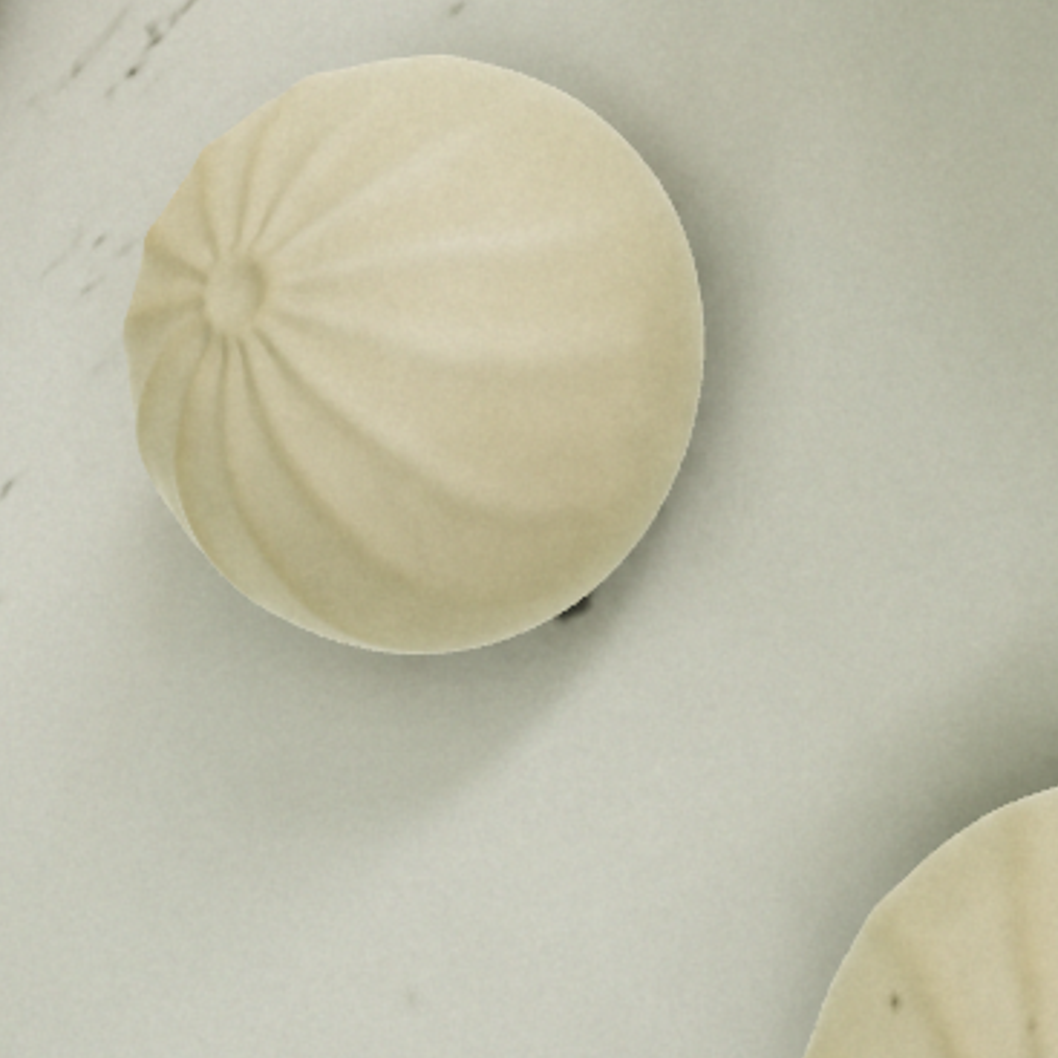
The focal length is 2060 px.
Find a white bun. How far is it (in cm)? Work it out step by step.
Position in the image: (318, 474)
Opposite edges: (341, 642), (486, 63)
Size in pixels = √((486 − 341)² + (642 − 63)²) = 597 px
Real size ≈ 4.9 cm
Depth = focal length × real size ÷ size in pixels = 2060 × 4.9 ÷ 597 = 16.9 cm
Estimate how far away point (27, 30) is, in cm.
23.3
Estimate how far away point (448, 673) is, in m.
0.192
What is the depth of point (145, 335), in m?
0.167
